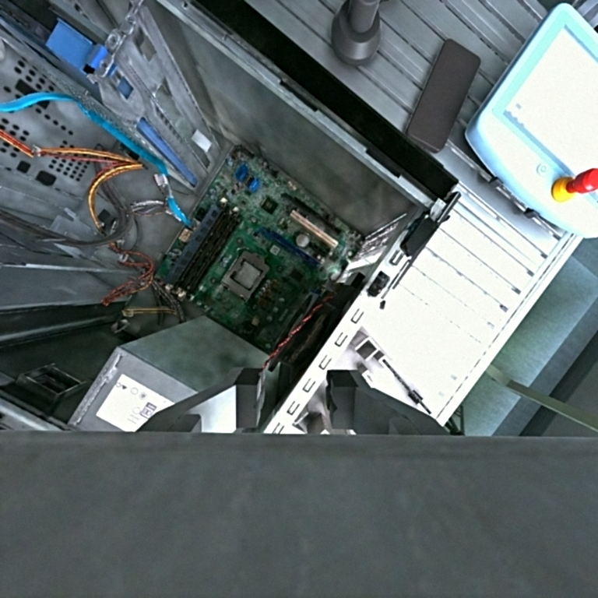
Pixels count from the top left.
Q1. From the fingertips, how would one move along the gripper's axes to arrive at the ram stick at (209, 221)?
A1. The hand-frame displacement from the fingertips to the ram stick at (209, 221) is 12.3 cm to the left, 13.8 cm up and 18.1 cm forward.

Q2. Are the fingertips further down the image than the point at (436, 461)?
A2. No.

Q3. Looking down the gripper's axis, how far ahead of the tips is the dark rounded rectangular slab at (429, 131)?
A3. The remaining forward travel before the fingers are even with the dark rounded rectangular slab is 22.1 cm.

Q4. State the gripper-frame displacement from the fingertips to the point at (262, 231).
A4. To land the fingertips on the point at (262, 231), translate the gripper 5.3 cm to the left, 13.0 cm up and 20.4 cm forward.

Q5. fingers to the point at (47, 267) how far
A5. From the end effector fingertips to the point at (47, 267) it is 25.3 cm.

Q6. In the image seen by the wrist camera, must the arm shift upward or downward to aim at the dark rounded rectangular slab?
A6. To be aimed dead at the dark rounded rectangular slab, I should move in my camera view up.

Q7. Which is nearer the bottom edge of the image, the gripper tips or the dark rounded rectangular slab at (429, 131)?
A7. The gripper tips are nearer the bottom of the image than the dark rounded rectangular slab at (429, 131).

